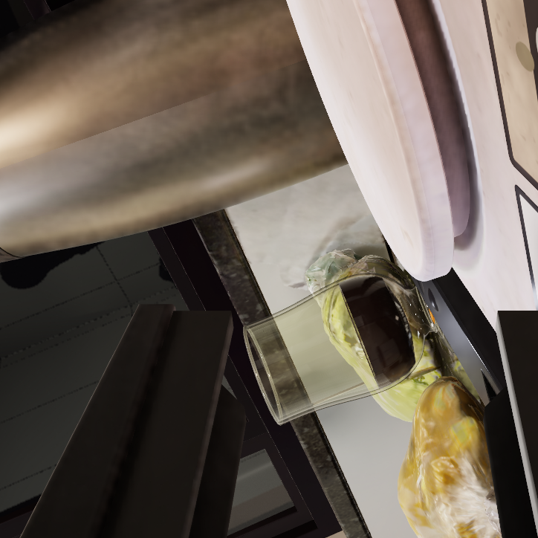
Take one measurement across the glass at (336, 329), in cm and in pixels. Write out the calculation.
Real size: about 6.8 cm
Edge pixels: (317, 290), (368, 396)
Size in pixels = sqrt((368 - 317)^2 + (396 - 290)^2) = 118 px
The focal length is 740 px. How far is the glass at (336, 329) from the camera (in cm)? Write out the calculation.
Distance = focal length * real size / size in pixels = 740 * 6.8 / 118 = 42.6 cm
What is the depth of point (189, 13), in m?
0.35
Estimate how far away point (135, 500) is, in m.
0.07
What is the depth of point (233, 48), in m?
0.35
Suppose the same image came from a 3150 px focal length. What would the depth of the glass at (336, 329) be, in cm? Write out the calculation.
Distance = focal length * real size / size in pixels = 3150 * 6.8 / 118 = 181.5 cm
